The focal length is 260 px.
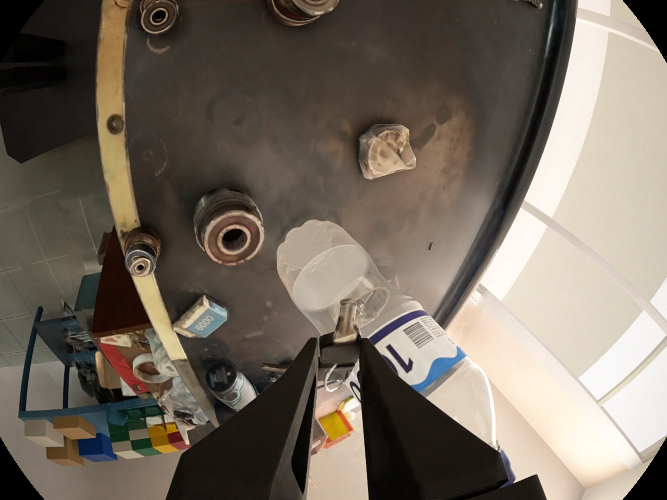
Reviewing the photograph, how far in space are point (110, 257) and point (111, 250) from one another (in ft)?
0.087

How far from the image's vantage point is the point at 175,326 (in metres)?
0.235

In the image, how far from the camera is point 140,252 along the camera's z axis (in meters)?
0.154

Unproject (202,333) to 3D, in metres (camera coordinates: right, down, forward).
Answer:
(-0.139, 0.089, 0.248)

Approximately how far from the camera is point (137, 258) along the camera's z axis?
15.1cm

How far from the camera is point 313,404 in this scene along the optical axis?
8.8 cm

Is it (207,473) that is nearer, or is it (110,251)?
(207,473)

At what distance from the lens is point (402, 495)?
0.035m

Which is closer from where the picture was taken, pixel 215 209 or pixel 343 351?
pixel 343 351

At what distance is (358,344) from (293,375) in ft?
0.126

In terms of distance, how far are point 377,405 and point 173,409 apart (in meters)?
0.635

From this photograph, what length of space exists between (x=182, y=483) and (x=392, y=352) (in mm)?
134

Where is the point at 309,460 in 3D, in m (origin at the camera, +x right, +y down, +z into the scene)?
(-0.009, 0.077, 0.075)

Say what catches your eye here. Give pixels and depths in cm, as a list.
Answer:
- blue carton (189, 322): 23.1 cm
- large brown bearing (254, 241): 18.9 cm
- black headed keys (343, 341): 10.0 cm

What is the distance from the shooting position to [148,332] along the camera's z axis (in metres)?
0.341

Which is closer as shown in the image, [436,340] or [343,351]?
[343,351]

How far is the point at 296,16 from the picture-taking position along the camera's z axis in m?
0.122

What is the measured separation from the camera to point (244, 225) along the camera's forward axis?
0.177 meters
